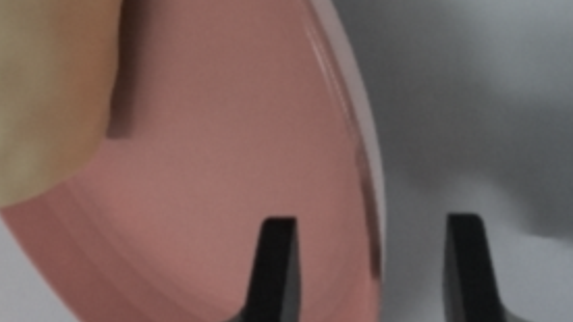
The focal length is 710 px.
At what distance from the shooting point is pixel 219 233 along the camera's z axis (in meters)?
0.223

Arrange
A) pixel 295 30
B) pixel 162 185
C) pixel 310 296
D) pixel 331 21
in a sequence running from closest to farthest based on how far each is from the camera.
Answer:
pixel 331 21 → pixel 295 30 → pixel 310 296 → pixel 162 185

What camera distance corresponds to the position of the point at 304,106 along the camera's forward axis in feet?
0.555

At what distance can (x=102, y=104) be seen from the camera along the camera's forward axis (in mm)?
213

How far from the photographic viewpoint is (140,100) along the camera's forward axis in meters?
0.221

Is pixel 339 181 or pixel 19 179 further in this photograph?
pixel 19 179

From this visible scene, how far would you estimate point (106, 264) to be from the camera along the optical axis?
27.1 cm

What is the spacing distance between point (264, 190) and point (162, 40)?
0.162 ft

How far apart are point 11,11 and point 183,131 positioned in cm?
6.4

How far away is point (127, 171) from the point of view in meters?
0.246

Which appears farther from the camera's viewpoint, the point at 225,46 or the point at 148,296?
the point at 148,296

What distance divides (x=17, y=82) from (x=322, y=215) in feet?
0.264

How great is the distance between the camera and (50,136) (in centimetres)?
20.0

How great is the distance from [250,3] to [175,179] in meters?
0.078

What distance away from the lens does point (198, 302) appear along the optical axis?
0.817ft

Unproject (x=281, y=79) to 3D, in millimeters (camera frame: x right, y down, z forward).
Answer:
(-1, -19, 171)

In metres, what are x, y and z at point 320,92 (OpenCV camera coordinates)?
(0.008, -0.016, 0.163)

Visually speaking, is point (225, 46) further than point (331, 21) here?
Yes

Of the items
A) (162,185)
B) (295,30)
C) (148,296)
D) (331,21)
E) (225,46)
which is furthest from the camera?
(148,296)

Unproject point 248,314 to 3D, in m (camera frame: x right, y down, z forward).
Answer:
(-0.006, 0.023, 0.113)

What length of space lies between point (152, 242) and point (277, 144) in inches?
3.58

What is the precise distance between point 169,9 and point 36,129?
0.153ft

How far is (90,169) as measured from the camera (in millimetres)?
265
